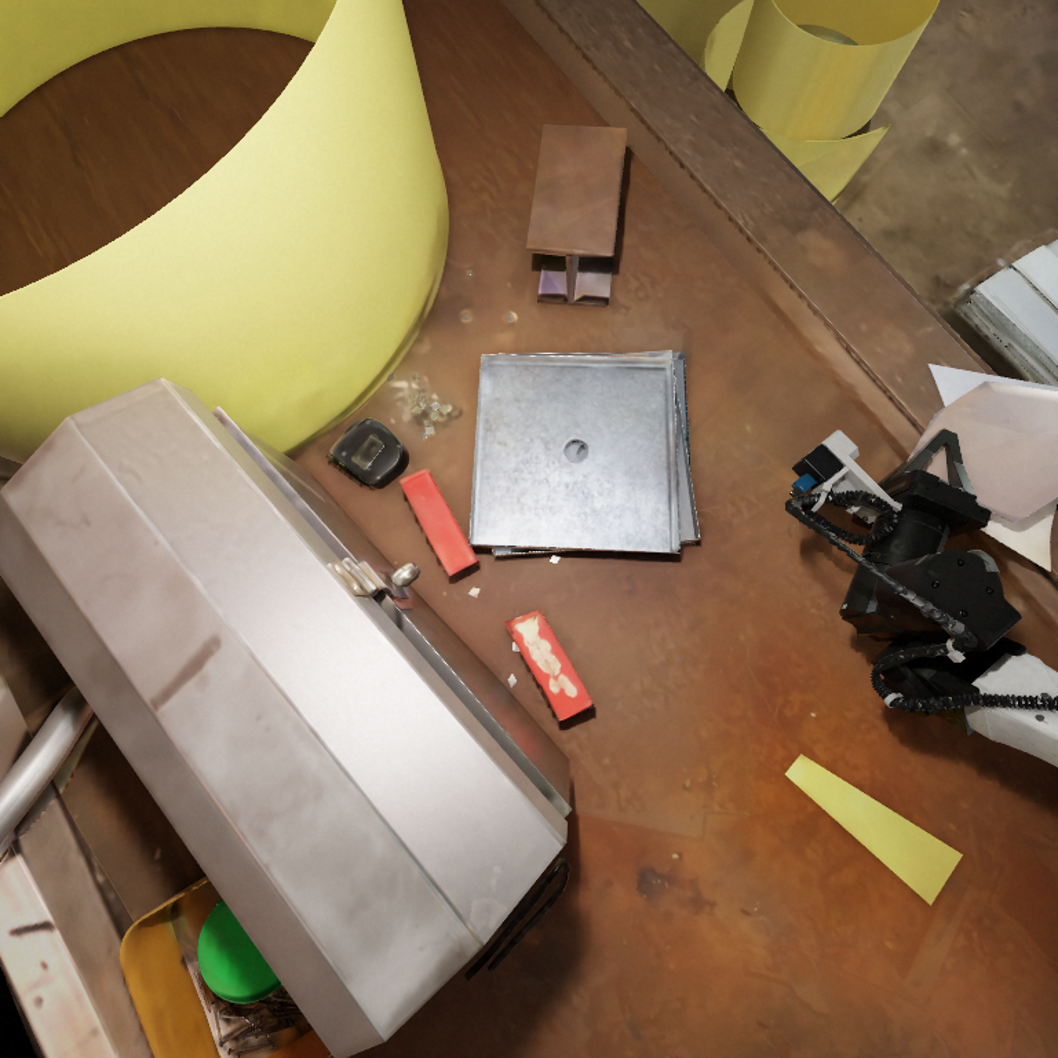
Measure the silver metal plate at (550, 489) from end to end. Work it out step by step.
Actual size ≈ 23.7 cm
Edge pixels: (474, 449), (677, 455)
Apparent size = √((677 − 474)² + (455 − 449)²) = 203 px
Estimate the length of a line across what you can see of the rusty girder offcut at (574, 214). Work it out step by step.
Actual size ≈ 9.7 cm
Edge pixels: (531, 210), (616, 219)
Apparent size = √((616 − 531)² + (219 − 210)²) = 85 px
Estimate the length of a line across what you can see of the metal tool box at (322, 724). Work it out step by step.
Actual size ≈ 45.4 cm
Edge pixels: (96, 403), (480, 949)
Apparent size = √((480 − 96)² + (949 − 403)²) = 668 px
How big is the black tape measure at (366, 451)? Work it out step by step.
Actual size ≈ 8.3 cm
Edge pixels: (344, 432), (397, 477)
Apparent size = √((397 − 344)² + (477 − 432)²) = 70 px
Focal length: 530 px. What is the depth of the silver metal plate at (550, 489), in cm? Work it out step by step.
Distance = focal length × actual size ÷ apparent size = 530 × 23.7 ÷ 203 = 61.9 cm
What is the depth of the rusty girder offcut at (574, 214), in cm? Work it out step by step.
Distance = focal length × actual size ÷ apparent size = 530 × 9.7 ÷ 85 = 60.5 cm
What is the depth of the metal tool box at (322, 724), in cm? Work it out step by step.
Distance = focal length × actual size ÷ apparent size = 530 × 45.4 ÷ 668 = 36.0 cm
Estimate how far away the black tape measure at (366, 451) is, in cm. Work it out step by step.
Distance = focal length × actual size ÷ apparent size = 530 × 8.3 ÷ 70 = 62.8 cm
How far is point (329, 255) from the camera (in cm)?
48.4
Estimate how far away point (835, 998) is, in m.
0.533
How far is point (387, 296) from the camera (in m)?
0.594
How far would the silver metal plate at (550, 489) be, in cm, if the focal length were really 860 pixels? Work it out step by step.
Distance = focal length × actual size ÷ apparent size = 860 × 23.7 ÷ 203 = 100.4 cm
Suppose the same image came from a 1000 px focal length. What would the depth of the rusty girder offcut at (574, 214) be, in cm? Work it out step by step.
Distance = focal length × actual size ÷ apparent size = 1000 × 9.7 ÷ 85 = 114.1 cm
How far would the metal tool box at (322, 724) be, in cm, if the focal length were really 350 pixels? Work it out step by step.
Distance = focal length × actual size ÷ apparent size = 350 × 45.4 ÷ 668 = 23.8 cm
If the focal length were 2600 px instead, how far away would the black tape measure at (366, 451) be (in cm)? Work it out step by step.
Distance = focal length × actual size ÷ apparent size = 2600 × 8.3 ÷ 70 = 308.3 cm
